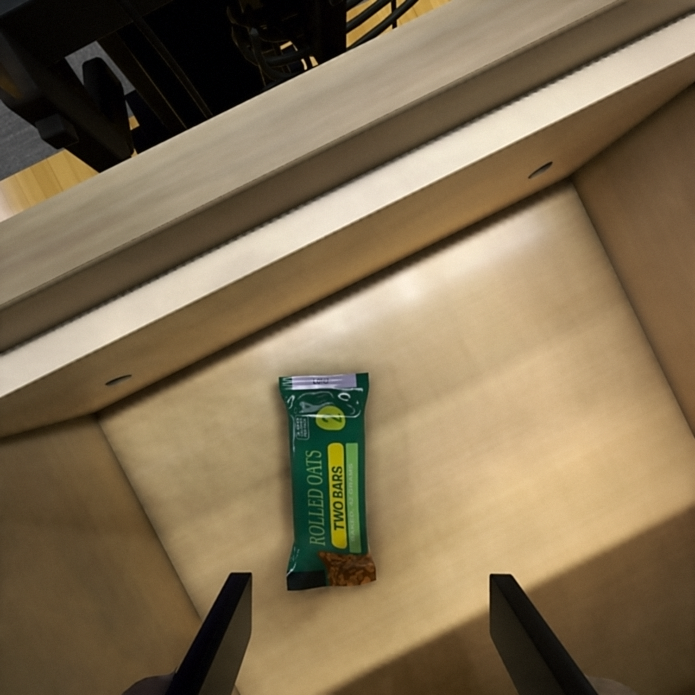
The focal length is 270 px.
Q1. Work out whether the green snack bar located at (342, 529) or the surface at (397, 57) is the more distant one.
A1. I think the green snack bar located at (342, 529).

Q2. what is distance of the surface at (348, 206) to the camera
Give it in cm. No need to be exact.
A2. The camera is 8 cm from the surface at (348, 206).

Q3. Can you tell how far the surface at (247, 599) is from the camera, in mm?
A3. Roughly 84 mm.

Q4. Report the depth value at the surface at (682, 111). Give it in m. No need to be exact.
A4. I'd say 0.12 m.

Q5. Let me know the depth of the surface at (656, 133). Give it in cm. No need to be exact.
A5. 13 cm or so.

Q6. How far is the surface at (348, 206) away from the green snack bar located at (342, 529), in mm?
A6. Close to 162 mm.

